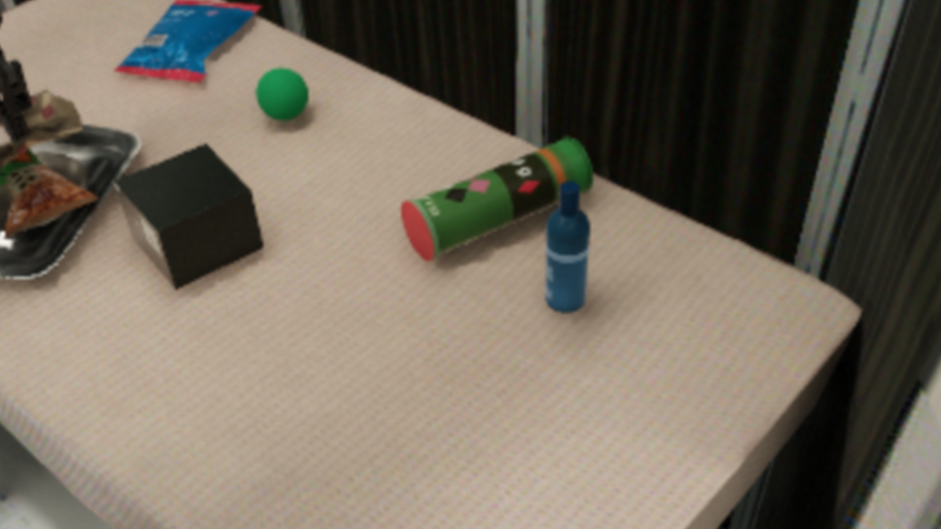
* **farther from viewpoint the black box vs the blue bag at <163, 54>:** The blue bag.
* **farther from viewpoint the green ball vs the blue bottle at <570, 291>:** The green ball.
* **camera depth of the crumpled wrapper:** 119.1 cm.
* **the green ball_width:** 6.3 cm.
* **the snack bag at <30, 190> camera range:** 120.3 cm.
